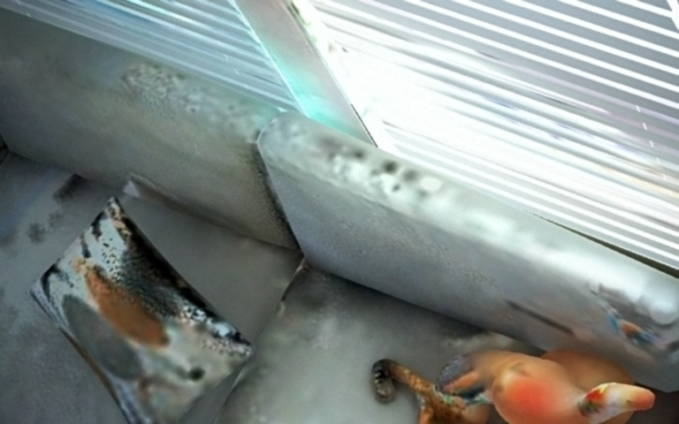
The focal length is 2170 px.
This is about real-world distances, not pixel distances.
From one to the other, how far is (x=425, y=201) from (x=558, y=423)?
0.47m

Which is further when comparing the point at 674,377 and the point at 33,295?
the point at 33,295

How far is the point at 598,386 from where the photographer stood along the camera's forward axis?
146.36 inches

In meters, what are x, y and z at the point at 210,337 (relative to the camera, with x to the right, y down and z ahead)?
(-0.250, 0.245, 4.214)

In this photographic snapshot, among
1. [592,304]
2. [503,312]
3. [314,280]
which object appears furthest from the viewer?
[314,280]

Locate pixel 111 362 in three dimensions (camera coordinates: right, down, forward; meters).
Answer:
(-0.448, 0.297, 4.265)

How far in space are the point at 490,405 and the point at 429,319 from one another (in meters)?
0.23

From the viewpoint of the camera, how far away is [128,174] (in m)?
4.50

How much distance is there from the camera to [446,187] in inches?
154.51

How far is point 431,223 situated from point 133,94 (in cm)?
70.6

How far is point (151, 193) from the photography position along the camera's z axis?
4.50 meters

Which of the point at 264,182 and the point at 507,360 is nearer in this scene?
the point at 507,360

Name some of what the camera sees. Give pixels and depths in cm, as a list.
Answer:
- orange plush toy [501, 380]: 382.2 cm
- patterned cushion [141, 334]: 424.7 cm

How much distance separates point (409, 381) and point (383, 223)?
309 millimetres

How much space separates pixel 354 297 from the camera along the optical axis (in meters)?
4.28

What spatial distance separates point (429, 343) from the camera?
4.18 m

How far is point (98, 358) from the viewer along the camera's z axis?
428.7 cm

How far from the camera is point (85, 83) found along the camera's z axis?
14.129 ft
